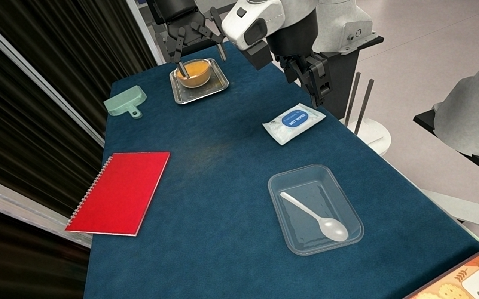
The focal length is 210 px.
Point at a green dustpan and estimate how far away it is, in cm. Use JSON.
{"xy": [114, 109], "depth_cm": 71.4}
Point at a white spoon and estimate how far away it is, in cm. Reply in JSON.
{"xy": [336, 229], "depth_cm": 34.7}
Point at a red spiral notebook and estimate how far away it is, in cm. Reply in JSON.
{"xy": [112, 194], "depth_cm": 48.3}
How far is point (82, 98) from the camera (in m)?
0.857
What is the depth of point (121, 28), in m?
0.945
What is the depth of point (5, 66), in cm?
60.6
